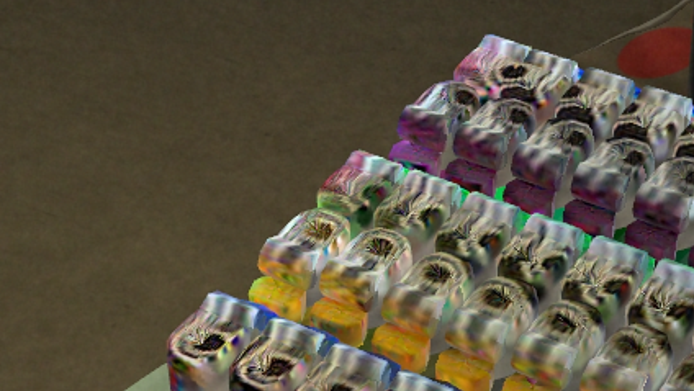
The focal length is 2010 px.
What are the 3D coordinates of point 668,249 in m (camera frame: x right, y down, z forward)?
(0.059, 0.010, 0.371)

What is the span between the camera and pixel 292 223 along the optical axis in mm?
368

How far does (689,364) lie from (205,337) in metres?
0.082

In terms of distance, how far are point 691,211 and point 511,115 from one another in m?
0.043

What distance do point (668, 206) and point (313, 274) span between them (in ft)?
0.221

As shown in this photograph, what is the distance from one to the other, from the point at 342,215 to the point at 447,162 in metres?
0.035

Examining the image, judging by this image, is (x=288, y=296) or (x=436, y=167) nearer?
(x=288, y=296)

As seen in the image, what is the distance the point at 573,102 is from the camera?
0.399 meters

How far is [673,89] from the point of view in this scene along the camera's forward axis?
0.981 meters

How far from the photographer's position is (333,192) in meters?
0.376

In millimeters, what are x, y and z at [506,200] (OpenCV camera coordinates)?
(30, 1, 384)

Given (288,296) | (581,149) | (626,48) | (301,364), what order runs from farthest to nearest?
(626,48), (581,149), (288,296), (301,364)

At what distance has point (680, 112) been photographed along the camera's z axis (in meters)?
0.396

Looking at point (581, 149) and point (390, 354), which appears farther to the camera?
point (581, 149)

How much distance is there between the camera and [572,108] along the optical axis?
397 millimetres

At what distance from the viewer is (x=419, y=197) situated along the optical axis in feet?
1.229

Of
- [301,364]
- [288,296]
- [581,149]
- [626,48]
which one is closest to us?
[301,364]

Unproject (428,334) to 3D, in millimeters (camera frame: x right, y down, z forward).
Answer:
(14, 24, 349)

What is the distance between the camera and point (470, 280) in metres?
0.356

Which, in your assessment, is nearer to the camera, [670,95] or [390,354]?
[390,354]

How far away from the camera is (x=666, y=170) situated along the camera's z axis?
38.1 cm

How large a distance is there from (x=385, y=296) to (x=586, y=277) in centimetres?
3.6

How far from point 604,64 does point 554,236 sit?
2.115 ft
